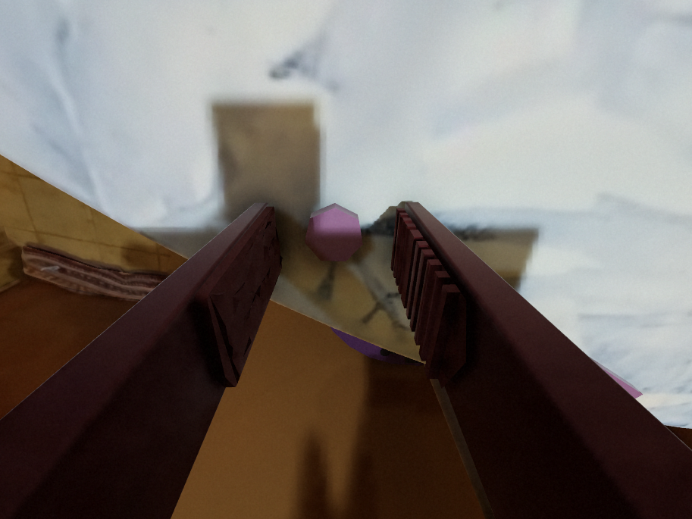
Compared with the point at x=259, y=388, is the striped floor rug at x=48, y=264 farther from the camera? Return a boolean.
True
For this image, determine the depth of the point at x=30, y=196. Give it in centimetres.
78.3
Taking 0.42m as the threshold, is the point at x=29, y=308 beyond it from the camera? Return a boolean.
True
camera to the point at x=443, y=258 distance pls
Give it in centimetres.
4.8
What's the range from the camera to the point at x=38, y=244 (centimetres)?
86.1
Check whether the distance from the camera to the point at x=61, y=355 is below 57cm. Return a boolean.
False
